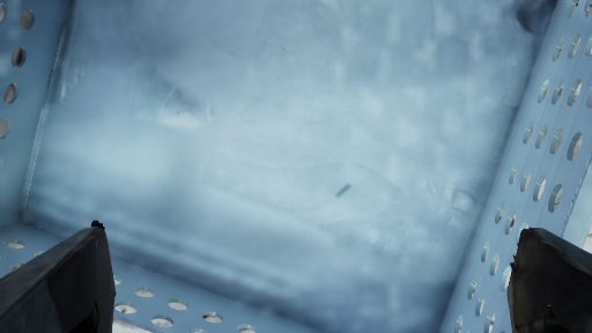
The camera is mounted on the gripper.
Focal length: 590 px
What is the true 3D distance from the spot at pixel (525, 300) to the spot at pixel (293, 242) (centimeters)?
14.9 centimeters.
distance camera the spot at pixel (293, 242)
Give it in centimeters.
24.7 centimeters.
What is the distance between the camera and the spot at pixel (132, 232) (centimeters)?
25.9 centimeters.
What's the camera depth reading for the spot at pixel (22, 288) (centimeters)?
7.8 centimeters.
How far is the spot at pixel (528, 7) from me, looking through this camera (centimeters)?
22.1 centimeters.
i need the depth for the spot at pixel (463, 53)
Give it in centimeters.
22.7 centimeters.
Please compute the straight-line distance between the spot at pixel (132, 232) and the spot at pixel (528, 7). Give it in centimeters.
18.6 centimeters.
